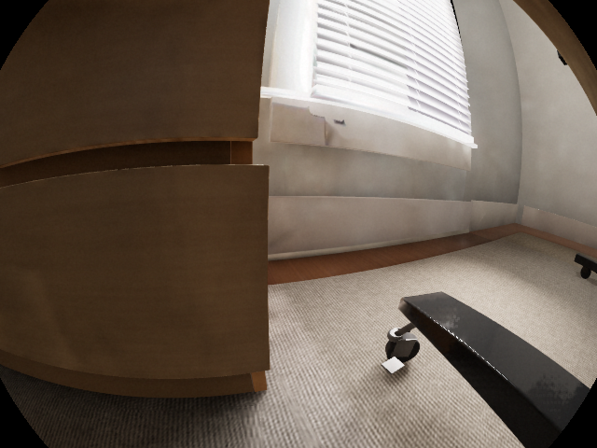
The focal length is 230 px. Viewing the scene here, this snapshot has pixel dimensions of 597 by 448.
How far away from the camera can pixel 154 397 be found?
20.0cm

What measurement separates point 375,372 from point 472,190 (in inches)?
49.20

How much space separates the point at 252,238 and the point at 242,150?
0.070 meters

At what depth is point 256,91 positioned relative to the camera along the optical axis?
5.72 inches

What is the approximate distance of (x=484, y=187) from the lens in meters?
1.106

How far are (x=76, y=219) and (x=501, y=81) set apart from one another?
2159mm

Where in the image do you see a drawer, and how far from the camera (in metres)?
(91, 309), 0.135 metres

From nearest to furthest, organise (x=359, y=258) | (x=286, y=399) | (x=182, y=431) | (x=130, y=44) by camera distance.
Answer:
(x=130, y=44) → (x=182, y=431) → (x=286, y=399) → (x=359, y=258)

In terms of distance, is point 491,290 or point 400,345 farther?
point 491,290

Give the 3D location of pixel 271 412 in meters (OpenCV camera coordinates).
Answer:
(-0.033, 0.231, 0.218)

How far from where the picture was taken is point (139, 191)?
0.442 ft

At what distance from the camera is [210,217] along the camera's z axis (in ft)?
0.516

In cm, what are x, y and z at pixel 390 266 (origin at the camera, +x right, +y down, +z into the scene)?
(28.2, 13.0, 66.4)

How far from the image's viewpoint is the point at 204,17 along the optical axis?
0.114 m

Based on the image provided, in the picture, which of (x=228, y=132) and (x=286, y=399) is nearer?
(x=228, y=132)

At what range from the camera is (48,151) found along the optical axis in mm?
96

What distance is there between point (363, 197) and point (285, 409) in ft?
2.313

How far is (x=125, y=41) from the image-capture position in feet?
0.322
